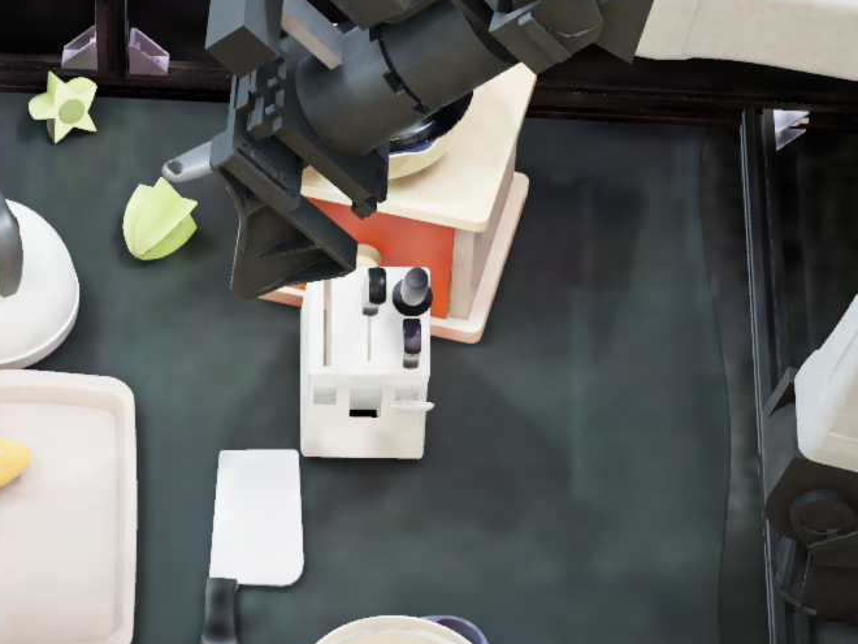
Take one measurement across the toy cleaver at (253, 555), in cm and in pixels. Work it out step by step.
Actual size ~ 5.4 cm
Endpoints: (212, 551), (302, 560)
Size in the image = sqrt((302 - 212)**2 + (560 - 551)**2) = 90 px
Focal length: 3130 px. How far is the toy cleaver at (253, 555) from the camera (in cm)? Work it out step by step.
Depth = focal length * actual size / size in the image = 3130 * 5.4 / 90 = 187.8 cm
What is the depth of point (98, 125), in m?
2.101
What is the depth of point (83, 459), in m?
1.893
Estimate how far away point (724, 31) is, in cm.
149.0
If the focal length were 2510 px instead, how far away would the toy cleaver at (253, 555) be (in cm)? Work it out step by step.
Depth = focal length * actual size / size in the image = 2510 * 5.4 / 90 = 150.6 cm
